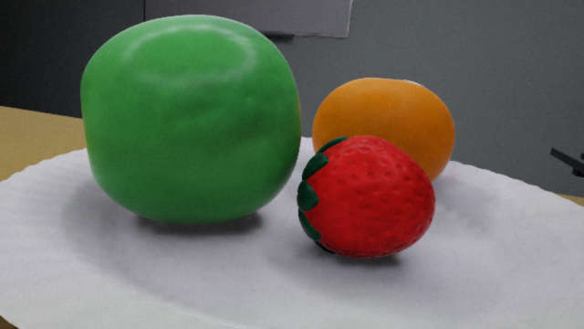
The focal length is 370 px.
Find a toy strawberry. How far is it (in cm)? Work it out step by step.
Location: (357, 187)
Edges: (296, 196), (435, 196)
Size in the image = 435 - 296 = 139 px
Real size ≈ 4.3 cm
Distance = focal length * real size / size in the image = 370 * 4.3 / 139 = 11.4 cm
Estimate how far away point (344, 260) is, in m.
0.128
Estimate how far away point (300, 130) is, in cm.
13.2
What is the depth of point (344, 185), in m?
0.111
